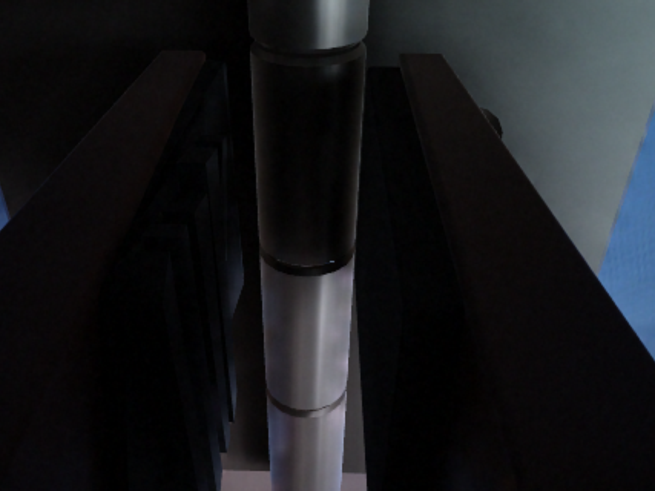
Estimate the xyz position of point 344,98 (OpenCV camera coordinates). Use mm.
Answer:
(2, -14, 61)

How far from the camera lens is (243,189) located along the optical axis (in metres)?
0.08

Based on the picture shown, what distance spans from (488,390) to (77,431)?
19 millimetres

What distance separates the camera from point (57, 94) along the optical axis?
0.225ft

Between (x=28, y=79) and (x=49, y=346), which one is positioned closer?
(x=49, y=346)

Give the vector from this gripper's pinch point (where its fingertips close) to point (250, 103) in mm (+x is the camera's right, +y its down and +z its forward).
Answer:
(-6, -9, 2)

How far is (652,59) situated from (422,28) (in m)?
0.02

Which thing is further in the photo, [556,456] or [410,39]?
[410,39]

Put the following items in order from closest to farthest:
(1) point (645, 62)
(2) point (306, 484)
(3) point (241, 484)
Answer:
(1) point (645, 62), (2) point (306, 484), (3) point (241, 484)

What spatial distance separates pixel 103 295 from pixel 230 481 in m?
0.16

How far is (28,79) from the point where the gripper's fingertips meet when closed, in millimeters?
32

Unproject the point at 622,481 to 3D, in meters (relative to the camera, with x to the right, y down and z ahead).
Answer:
(0.010, 0.008, 0.023)

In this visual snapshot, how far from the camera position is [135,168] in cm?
4.1

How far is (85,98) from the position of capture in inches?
2.72

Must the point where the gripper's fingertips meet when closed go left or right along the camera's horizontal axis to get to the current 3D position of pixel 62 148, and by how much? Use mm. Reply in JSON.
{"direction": "left", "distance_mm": 28}

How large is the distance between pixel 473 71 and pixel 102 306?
5.0 centimetres

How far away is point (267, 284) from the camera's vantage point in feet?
0.25

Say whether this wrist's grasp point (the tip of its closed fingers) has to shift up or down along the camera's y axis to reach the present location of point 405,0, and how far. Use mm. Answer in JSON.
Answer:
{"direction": "up", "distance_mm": 17}

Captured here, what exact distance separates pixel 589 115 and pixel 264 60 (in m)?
0.04

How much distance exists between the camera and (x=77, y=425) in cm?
2.9

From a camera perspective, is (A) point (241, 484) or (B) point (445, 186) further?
(A) point (241, 484)

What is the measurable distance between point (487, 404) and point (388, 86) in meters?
0.04

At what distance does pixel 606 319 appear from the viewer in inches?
1.17

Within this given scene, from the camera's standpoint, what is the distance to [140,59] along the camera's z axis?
6.7 cm

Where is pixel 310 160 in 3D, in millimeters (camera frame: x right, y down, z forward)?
(-2, -9, 63)

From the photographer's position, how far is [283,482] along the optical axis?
0.10 meters

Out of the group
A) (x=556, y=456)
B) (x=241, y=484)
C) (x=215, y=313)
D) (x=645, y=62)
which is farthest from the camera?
(x=241, y=484)
